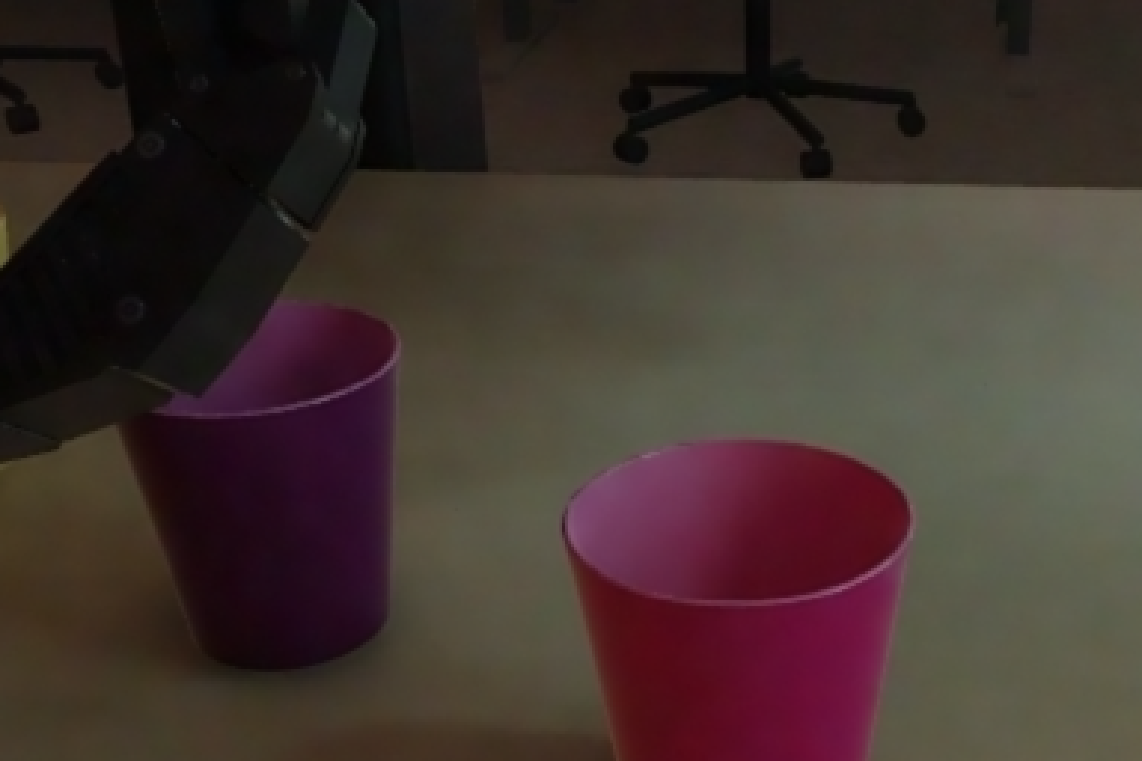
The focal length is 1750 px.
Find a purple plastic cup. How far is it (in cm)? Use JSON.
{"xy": [289, 593], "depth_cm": 46.3}
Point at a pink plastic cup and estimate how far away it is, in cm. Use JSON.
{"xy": [747, 658], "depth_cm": 35.8}
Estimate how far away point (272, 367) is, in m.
0.501
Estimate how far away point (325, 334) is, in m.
0.497
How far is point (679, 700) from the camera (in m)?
0.367
